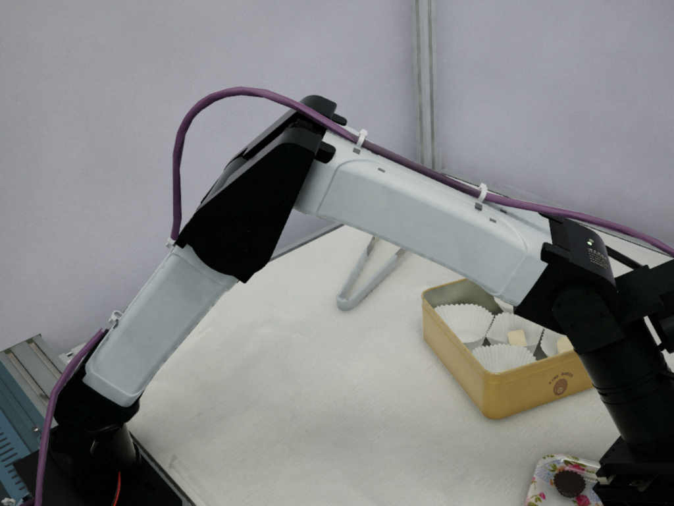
> Distance, the spot at (422, 73) to the spot at (421, 130)? Use centimeters.
11
> For the log: distance between the spot at (181, 501) and the dark round chocolate seen at (576, 485)? Use centimeters.
37
> Tell me the distance from the viewpoint to the dark round chocolate seen at (576, 485). Use centimeters.
69
